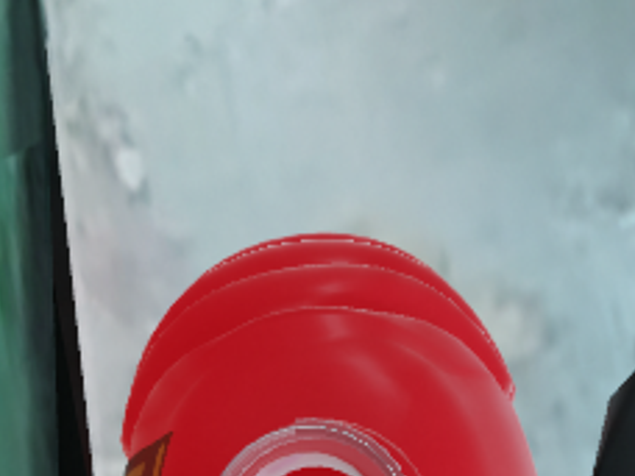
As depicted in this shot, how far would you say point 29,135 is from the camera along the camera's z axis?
0.953 feet

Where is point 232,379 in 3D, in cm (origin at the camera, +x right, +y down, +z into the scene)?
(-1.3, 2.2, 13.9)

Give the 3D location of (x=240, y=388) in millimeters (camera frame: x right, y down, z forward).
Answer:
(-11, 23, 138)

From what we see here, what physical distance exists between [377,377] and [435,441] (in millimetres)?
13

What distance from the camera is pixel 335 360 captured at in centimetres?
13.8

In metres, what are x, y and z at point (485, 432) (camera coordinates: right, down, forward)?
(0.027, 0.031, 0.145)

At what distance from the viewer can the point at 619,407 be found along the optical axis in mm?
98

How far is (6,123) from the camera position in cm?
29.2

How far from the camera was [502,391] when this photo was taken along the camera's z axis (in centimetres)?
17.1

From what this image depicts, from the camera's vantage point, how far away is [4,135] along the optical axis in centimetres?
29.1

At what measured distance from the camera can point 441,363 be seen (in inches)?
5.87

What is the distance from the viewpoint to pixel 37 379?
10.38 inches

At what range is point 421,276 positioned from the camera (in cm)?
17.8
